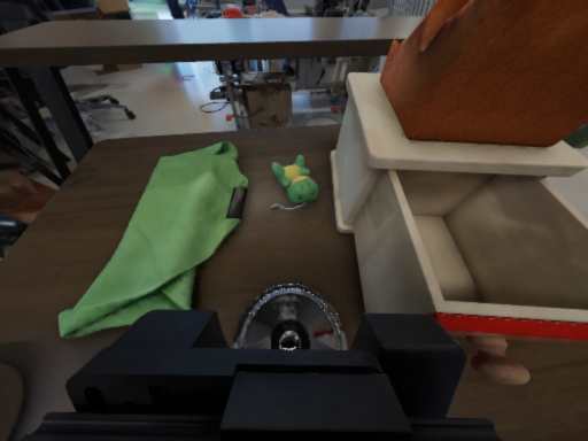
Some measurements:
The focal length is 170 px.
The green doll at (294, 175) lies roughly 18 centimeters from the fingertips.
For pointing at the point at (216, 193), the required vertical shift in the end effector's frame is up.
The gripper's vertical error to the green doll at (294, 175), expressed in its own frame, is 13 centimeters up.
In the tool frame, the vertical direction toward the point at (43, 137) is up.
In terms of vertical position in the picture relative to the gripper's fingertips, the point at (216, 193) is further up.
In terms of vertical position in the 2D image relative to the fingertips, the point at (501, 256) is further up.
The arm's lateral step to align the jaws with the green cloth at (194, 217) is 11 centimeters to the left.
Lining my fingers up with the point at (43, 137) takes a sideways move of 34 centimeters to the left.
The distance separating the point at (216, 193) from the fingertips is 18 centimeters.
